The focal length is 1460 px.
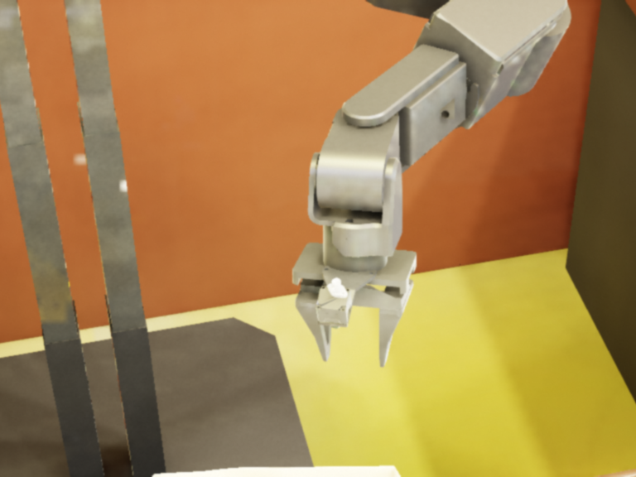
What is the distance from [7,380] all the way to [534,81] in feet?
4.216

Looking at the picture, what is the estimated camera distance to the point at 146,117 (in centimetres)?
259.8

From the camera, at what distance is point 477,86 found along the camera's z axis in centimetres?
137.7

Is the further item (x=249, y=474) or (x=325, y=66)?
(x=325, y=66)

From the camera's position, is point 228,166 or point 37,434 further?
point 228,166

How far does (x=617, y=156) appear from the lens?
8.638ft

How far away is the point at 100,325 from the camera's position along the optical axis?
290.5cm

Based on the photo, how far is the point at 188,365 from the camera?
2.480 metres

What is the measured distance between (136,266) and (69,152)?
688mm

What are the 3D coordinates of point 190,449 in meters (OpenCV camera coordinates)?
(-0.205, 0.338, 2.343)

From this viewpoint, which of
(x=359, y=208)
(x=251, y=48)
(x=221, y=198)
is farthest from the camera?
(x=221, y=198)

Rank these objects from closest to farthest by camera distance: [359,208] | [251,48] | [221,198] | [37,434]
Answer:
[359,208], [37,434], [251,48], [221,198]

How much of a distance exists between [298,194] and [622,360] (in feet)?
2.283

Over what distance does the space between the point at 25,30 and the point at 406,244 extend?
3.001ft

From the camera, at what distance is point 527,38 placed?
54.59 inches

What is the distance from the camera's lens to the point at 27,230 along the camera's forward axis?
74.73 inches

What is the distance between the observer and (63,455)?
2338mm

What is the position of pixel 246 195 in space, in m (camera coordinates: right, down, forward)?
(-0.136, -0.082, 2.767)

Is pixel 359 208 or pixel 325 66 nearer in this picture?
pixel 359 208

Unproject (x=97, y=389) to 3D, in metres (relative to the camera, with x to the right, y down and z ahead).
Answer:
(-0.368, 0.252, 2.442)

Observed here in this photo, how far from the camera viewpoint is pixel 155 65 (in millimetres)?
2531

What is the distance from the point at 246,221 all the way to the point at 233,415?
526 mm

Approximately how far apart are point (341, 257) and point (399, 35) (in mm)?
1390
